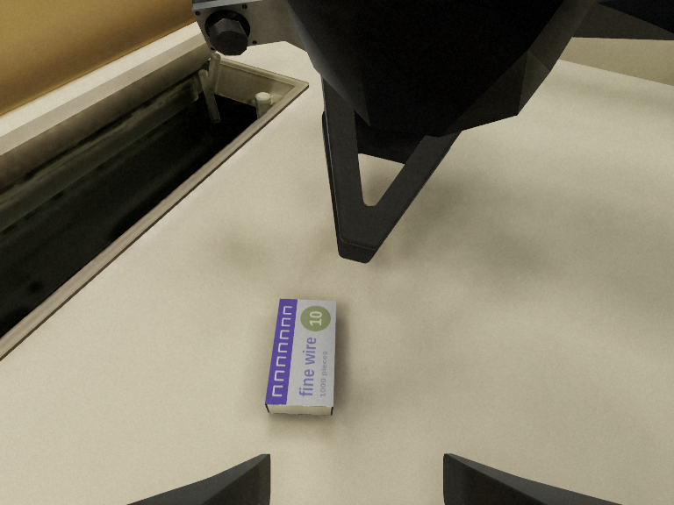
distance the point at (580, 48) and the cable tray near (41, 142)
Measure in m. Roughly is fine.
0.50
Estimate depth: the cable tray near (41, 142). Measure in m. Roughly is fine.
0.21
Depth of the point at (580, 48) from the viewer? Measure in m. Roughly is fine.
0.39
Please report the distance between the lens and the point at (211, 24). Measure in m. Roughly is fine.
0.17
